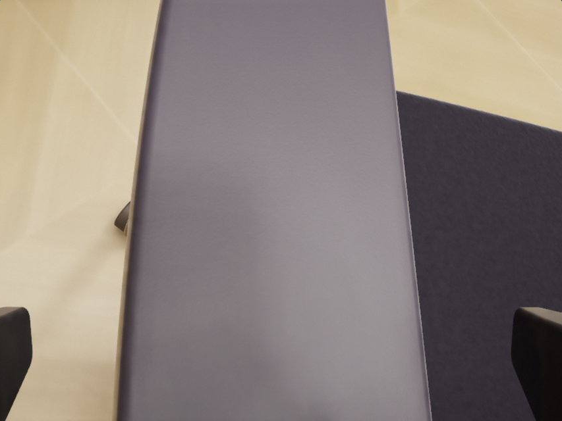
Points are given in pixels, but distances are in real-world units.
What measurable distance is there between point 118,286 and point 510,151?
0.532 meters

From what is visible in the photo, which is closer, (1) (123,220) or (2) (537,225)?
(2) (537,225)

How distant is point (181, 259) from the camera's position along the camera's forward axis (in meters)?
0.147

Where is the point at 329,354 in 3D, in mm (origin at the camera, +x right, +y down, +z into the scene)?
(11, 33, 150)

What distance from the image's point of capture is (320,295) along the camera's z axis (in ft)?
0.510

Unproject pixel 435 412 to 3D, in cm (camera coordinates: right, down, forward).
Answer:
(8.7, 11.4, 37.1)

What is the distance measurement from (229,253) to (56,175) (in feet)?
2.524

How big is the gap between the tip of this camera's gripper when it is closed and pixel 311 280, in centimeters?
3.8

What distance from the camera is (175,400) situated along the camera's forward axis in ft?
0.437

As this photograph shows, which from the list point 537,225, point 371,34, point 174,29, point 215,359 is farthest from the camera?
point 537,225

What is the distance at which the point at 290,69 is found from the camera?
182 mm

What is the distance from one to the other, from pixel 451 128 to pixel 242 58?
1.052 feet

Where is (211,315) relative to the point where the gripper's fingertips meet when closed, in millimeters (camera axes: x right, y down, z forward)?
(-13, 0, 24)

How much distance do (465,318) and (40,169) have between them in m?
0.637

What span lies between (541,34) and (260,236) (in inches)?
54.68

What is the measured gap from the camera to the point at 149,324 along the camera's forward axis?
138 mm

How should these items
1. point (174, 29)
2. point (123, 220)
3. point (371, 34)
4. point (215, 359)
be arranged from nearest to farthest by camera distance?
1. point (215, 359)
2. point (174, 29)
3. point (371, 34)
4. point (123, 220)

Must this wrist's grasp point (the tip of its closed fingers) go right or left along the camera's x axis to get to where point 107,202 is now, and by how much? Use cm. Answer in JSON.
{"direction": "left", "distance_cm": 22.9}

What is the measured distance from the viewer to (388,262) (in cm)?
16.6

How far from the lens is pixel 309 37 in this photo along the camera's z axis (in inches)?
7.47

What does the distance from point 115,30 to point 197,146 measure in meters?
0.901

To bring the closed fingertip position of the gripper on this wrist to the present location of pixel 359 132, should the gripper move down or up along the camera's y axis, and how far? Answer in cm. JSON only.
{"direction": "up", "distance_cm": 4.5}

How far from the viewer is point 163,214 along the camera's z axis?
150mm

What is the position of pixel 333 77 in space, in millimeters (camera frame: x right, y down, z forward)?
(15, -37, 186)

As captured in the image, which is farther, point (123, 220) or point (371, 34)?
point (123, 220)

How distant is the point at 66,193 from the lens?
0.860 meters

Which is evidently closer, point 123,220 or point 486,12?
point 123,220
